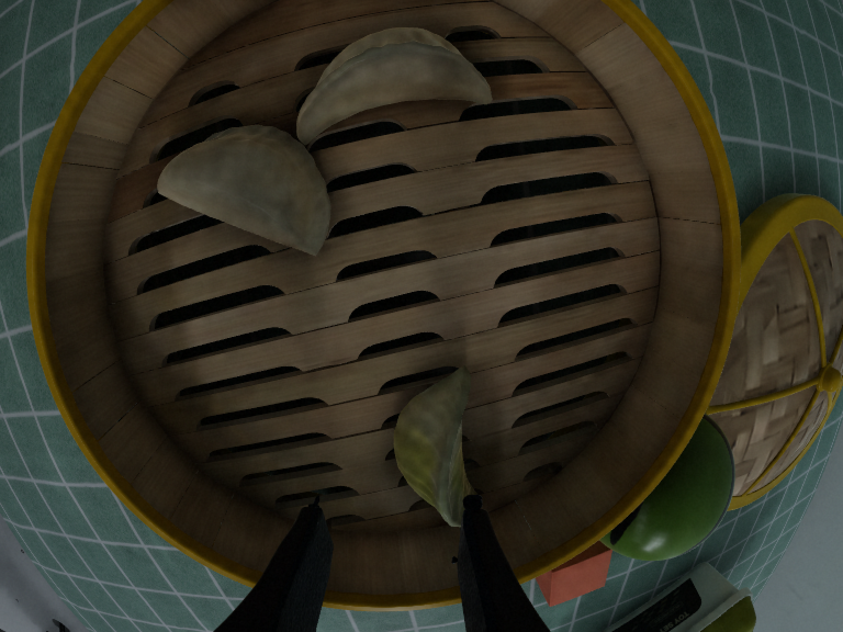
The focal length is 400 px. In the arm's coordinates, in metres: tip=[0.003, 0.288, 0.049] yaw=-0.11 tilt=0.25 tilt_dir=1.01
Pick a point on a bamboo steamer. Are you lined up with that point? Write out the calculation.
Bamboo steamer: at (624, 441)
Where the gripper would land: (388, 443)
Gap right in the picture ≈ 0.089 m
Gap up in the picture ≈ -0.001 m
Picture right, in the arm's axes = (cos(yaw), sin(yaw)) = (cos(-0.11), sin(-0.11)) = (0.994, -0.110)
Picture up, in the arm's axes = (-sin(yaw), cos(yaw)) = (0.110, 0.994)
Move = gap right * picture right + gap up * picture up = 0.089 * (0.994, -0.110) + (-0.001) * (0.110, 0.994) = (0.088, -0.011) m
Goal = tip + move = (0.003, 0.288) + (0.088, -0.011) = (0.091, 0.277) m
Length of the move = sqrt(0.088^2 + (-0.011)^2) = 0.089 m
Lined up (within 0.02 m)? 0.089 >= 0.02, so no
